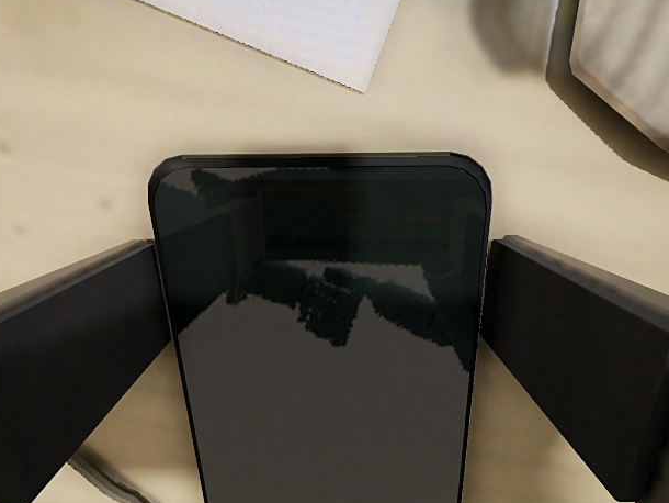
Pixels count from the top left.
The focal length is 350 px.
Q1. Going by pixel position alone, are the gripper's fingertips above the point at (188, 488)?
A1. Yes.

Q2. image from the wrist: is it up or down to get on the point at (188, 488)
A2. Shift down.

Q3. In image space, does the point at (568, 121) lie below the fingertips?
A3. No.

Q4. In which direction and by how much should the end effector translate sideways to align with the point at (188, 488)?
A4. Estimate: 5.2 cm to the left.

